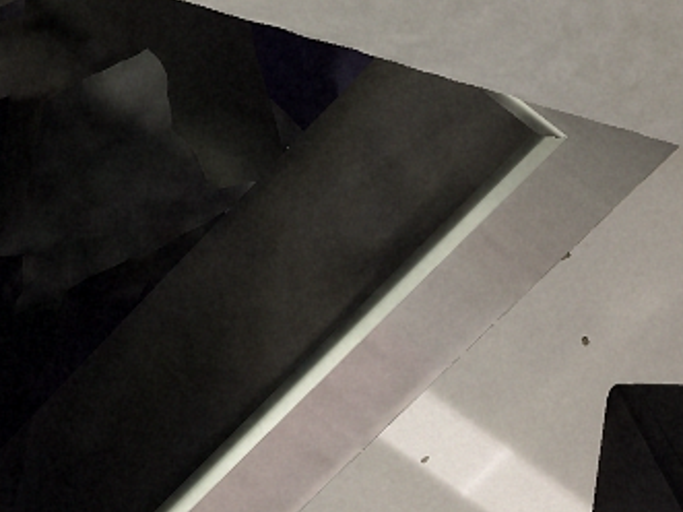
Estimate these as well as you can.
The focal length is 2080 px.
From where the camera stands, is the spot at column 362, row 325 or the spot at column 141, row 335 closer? the spot at column 362, row 325
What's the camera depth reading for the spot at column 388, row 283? ~35.2 cm
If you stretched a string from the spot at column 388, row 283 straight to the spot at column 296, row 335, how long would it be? ~2.7 cm
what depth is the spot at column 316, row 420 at ~36.1 cm
